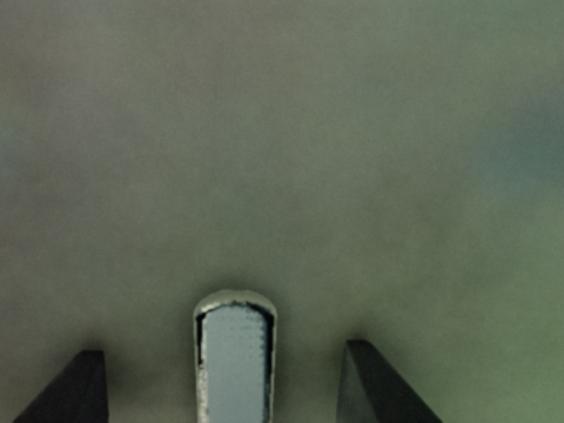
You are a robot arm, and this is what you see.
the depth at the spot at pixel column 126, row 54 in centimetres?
8.0
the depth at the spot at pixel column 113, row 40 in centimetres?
7.9
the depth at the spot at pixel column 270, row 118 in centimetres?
8.5
